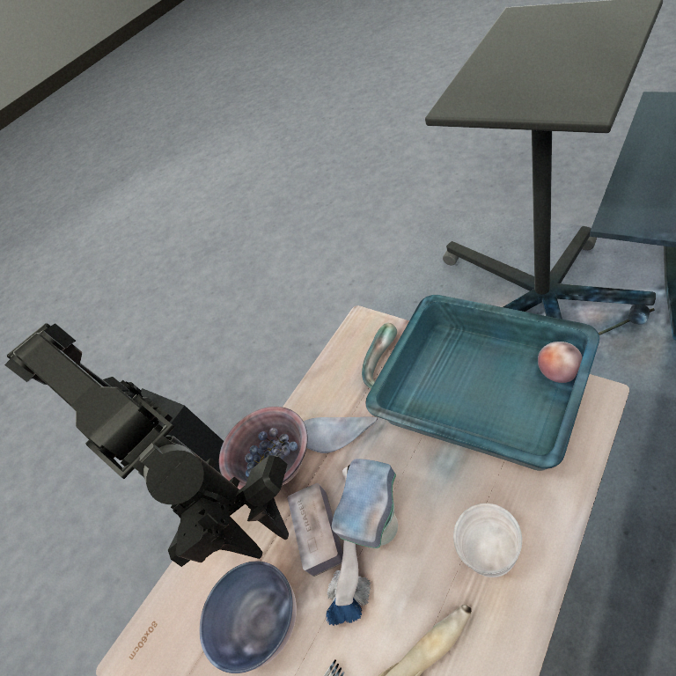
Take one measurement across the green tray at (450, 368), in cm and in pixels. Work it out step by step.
Physical size ≈ 33.8 cm
Endpoints: (396, 345), (580, 403)
Size in the image = √((580 − 396)² + (403 − 345)²) = 193 px
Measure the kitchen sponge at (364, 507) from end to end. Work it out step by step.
Physical size ≈ 11.9 cm
Endpoints: (353, 542), (379, 461)
Size in the image = √((379 − 353)² + (542 − 461)²) = 85 px
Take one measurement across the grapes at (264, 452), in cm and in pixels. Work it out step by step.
Physical size ≈ 8.8 cm
Endpoints: (247, 465), (288, 435)
Size in the image = √((288 − 247)² + (465 − 435)²) = 51 px
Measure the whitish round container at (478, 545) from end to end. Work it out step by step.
Physical size ≈ 9.5 cm
Endpoints: (457, 518), (517, 558)
Size in the image = √((517 − 457)² + (558 − 518)²) = 72 px
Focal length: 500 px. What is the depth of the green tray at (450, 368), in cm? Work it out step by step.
Depth = focal length × physical size / size in the image = 500 × 33.8 / 193 = 87.6 cm
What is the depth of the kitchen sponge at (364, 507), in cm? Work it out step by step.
Depth = focal length × physical size / size in the image = 500 × 11.9 / 85 = 70.0 cm
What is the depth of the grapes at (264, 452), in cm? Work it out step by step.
Depth = focal length × physical size / size in the image = 500 × 8.8 / 51 = 86.3 cm
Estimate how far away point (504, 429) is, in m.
0.861
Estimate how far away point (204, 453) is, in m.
1.162
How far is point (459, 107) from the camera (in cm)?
101.0
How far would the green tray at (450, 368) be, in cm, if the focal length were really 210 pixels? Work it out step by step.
Depth = focal length × physical size / size in the image = 210 × 33.8 / 193 = 36.8 cm
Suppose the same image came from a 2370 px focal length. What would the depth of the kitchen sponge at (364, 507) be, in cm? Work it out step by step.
Depth = focal length × physical size / size in the image = 2370 × 11.9 / 85 = 331.8 cm
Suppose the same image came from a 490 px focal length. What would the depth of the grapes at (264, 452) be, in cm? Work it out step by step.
Depth = focal length × physical size / size in the image = 490 × 8.8 / 51 = 84.5 cm
